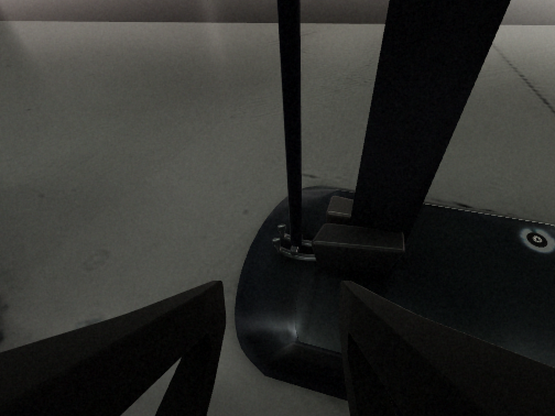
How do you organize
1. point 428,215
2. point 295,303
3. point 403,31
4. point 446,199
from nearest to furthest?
point 403,31 < point 295,303 < point 428,215 < point 446,199

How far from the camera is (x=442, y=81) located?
0.112 metres

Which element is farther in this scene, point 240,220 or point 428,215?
point 240,220

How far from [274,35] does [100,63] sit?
30.5 centimetres

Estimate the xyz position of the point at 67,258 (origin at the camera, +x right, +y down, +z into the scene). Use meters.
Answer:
(-0.169, 0.042, 0.257)

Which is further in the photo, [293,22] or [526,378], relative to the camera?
[293,22]

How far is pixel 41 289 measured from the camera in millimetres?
238

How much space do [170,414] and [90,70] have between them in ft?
1.924

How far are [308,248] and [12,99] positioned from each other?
49.0 centimetres

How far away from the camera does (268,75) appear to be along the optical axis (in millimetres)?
470

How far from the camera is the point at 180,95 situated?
1.443ft

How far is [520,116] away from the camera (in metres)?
0.358

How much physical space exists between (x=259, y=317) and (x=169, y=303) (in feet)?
0.499

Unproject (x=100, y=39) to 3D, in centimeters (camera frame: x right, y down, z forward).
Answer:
(-33.2, -31.9, 61.1)

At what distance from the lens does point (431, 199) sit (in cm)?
27.3

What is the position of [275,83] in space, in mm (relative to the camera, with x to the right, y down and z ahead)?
(0, -183, 451)

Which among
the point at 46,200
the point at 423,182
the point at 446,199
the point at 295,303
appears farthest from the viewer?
the point at 46,200

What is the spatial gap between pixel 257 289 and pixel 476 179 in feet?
0.790

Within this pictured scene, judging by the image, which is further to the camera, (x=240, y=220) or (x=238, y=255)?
(x=240, y=220)

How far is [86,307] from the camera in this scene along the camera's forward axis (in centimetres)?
22.5

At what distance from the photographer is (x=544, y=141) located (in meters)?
0.321

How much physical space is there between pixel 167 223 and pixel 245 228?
0.228ft

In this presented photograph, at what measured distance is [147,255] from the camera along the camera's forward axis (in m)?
0.252
